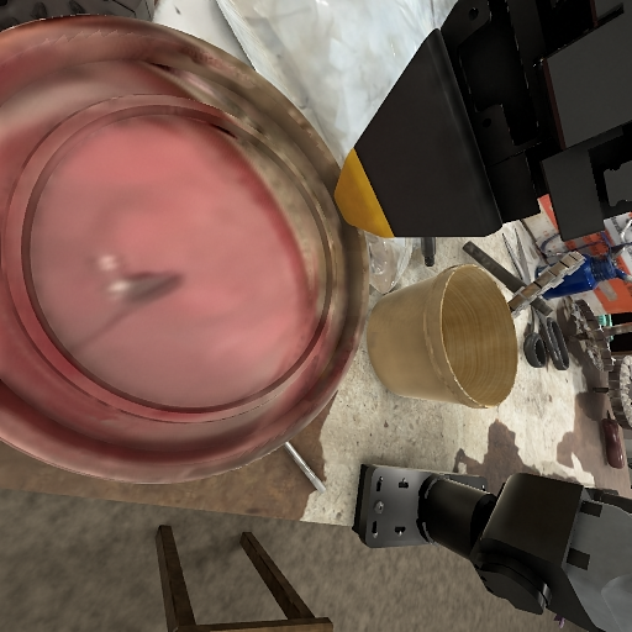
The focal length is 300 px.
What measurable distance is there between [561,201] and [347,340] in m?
0.095

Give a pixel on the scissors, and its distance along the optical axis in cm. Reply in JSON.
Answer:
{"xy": [556, 341], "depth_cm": 58.6}

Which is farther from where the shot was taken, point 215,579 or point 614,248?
point 215,579

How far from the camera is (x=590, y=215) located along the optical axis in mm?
75

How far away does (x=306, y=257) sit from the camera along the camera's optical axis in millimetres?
141

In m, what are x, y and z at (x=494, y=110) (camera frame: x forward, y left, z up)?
(0.085, -0.051, 0.059)

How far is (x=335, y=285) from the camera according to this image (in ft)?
0.486

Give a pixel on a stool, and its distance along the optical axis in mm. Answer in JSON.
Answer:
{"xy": [179, 607], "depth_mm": 584}

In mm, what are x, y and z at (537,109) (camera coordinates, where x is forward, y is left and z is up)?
(81, -61, 57)

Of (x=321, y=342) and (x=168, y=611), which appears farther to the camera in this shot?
(x=168, y=611)

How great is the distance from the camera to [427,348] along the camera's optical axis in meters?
0.269

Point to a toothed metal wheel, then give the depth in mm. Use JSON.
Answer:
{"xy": [601, 359], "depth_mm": 577}

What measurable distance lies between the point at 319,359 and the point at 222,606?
1260 millimetres

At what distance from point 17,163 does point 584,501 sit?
1.169 ft

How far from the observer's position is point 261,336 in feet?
0.411

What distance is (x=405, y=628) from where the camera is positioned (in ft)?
4.256

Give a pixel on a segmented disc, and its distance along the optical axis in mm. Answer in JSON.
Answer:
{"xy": [568, 266], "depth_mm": 368}

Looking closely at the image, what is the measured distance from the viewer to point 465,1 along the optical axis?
7.7 cm

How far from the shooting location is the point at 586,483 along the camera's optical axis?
0.592 meters

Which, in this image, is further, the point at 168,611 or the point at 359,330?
the point at 168,611
